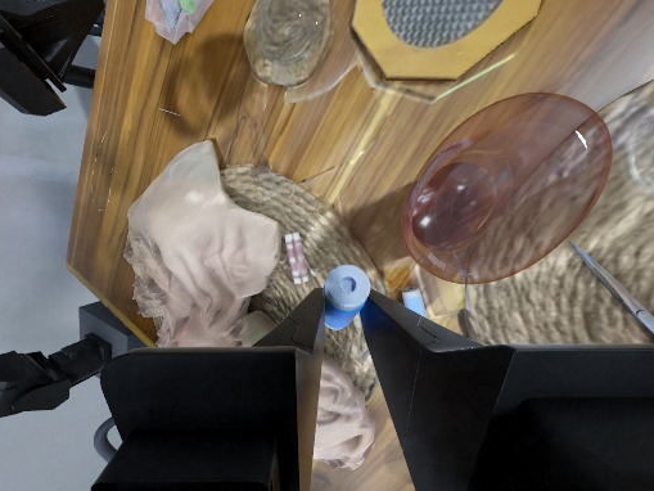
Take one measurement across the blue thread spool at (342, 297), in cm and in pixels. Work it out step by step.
Real size ≈ 1.6 cm
Edges: (323, 287), (362, 307)
Apparent size = √((362 - 323)² + (307 - 287)²) = 44 px
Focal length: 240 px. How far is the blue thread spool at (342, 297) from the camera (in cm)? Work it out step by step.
Distance = focal length · real size / apparent size = 240 · 1.6 / 44 = 8.7 cm
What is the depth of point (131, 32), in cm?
30.4
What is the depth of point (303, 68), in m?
0.23
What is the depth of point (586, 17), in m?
0.17
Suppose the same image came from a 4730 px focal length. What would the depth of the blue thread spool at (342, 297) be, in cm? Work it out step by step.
Distance = focal length · real size / apparent size = 4730 · 1.6 / 44 = 172.0 cm
